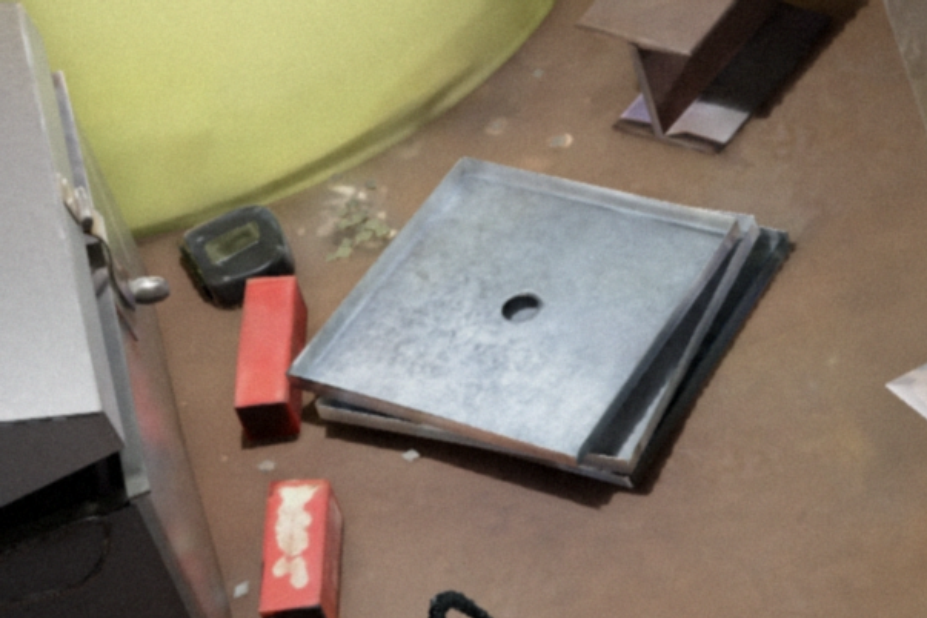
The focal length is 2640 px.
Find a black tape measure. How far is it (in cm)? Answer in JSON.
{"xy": [257, 254], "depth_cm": 190.5}
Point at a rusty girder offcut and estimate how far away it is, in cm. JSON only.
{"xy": [692, 105], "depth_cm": 195.3}
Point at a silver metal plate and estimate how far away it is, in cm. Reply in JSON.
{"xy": [637, 289], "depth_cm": 179.3}
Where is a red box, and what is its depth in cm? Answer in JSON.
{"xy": [295, 594], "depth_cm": 164.0}
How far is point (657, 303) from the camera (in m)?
1.779
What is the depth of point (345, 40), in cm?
193.5
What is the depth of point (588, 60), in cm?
203.4
